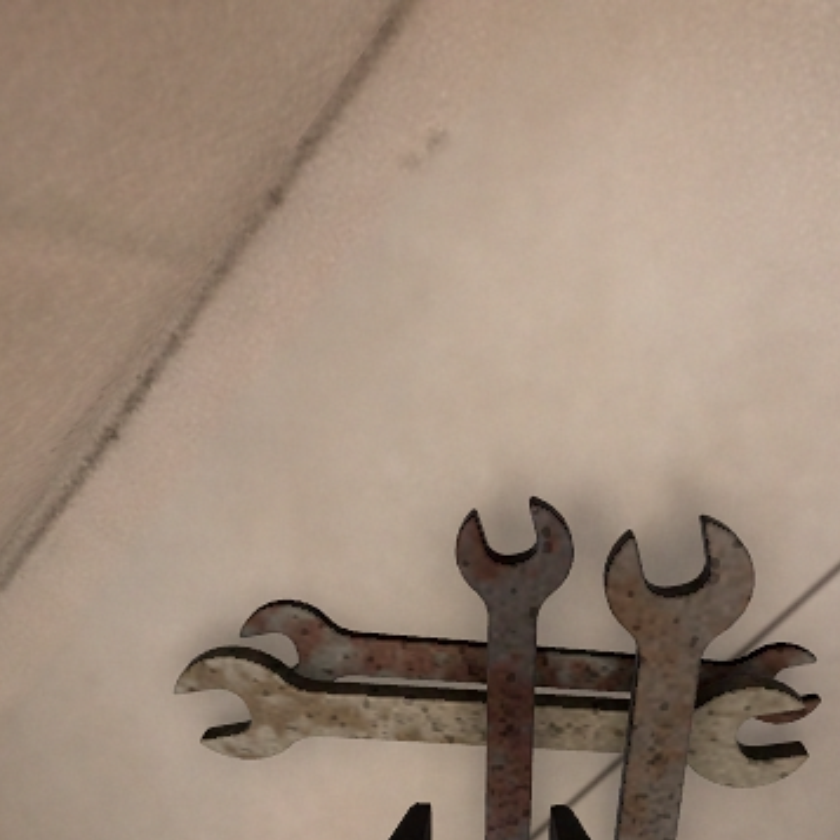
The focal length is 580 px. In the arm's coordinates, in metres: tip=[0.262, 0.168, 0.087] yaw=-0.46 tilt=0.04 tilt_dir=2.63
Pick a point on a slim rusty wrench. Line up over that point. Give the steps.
Slim rusty wrench: at (460, 657)
Going straight down, the gripper lands at: (495, 741)
Error right in the picture ≈ -0.009 m
Error up in the picture ≈ 0.013 m
Picture right, in the arm's axes = (cos(yaw), sin(yaw)) = (cos(-0.46), sin(-0.46)) = (0.896, -0.444)
Picture up, in the arm's axes = (-sin(yaw), cos(yaw)) = (0.444, 0.896)
Move = error right × picture right + error up × picture up = -0.009 × (0.896, -0.444) + 0.013 × (0.444, 0.896) = (-0.002, 0.016) m
New position = tip + move = (0.262, 0.168) + (-0.002, 0.016) = (0.260, 0.184) m
Distance to move = √((-0.002)² + 0.016²) = 0.016 m
Lined up already (within 0.02 m)? 0.016 < 0.02, so yes
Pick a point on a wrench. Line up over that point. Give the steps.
Wrench: at (325, 704)
Going straight down, the gripper lands at: (495, 741)
Error right in the picture ≈ -0.038 m
Error up in the picture ≈ 0.004 m
Picture right, in the arm's axes = (cos(yaw), sin(yaw)) = (cos(-0.46), sin(-0.46)) = (0.896, -0.444)
Picture up, in the arm's axes = (-sin(yaw), cos(yaw)) = (0.444, 0.896)
Move = error right × picture right + error up × picture up = -0.038 × (0.896, -0.444) + 0.004 × (0.444, 0.896) = (-0.032, 0.020) m
New position = tip + move = (0.262, 0.168) + (-0.032, 0.020) = (0.230, 0.188) m
Distance to move = √((-0.032)² + 0.020²) = 0.038 m
Lined up already (within 0.02 m)? 0.038 ≥ 0.02, so no
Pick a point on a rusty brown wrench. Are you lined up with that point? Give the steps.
Rusty brown wrench: at (507, 770)
Going straight down, the gripper lands at: (495, 741)
Error right in the picture ≈ 0.003 m
Error up in the picture ≈ -0.008 m
Picture right, in the arm's axes = (cos(yaw), sin(yaw)) = (cos(-0.46), sin(-0.46)) = (0.896, -0.444)
Picture up, in the arm's axes = (-sin(yaw), cos(yaw)) = (0.444, 0.896)
Move = error right × picture right + error up × picture up = 0.003 × (0.896, -0.444) + (-0.008) × (0.444, 0.896) = (-0.001, -0.009) m
New position = tip + move = (0.262, 0.168) + (-0.001, -0.009) = (0.261, 0.159) m
Distance to move = √((-0.001)² + (-0.009)²) = 0.009 m
Lined up (within 0.02 m)? 0.009 < 0.02, so yes
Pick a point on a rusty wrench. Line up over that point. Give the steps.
Rusty wrench: at (688, 617)
Going straight down, the gripper lands at: (495, 741)
Error right in the picture ≈ 0.035 m
Error up in the picture ≈ 0.032 m
Picture right, in the arm's axes = (cos(yaw), sin(yaw)) = (cos(-0.46), sin(-0.46)) = (0.896, -0.444)
Picture up, in the arm's axes = (-sin(yaw), cos(yaw)) = (0.444, 0.896)
Move = error right × picture right + error up × picture up = 0.035 × (0.896, -0.444) + 0.032 × (0.444, 0.896) = (0.046, 0.013) m
New position = tip + move = (0.262, 0.168) + (0.046, 0.013) = (0.308, 0.181) m
Distance to move = √(0.046² + 0.013²) = 0.048 m
Lined up already (within 0.02 m)? 0.048 ≥ 0.02, so no
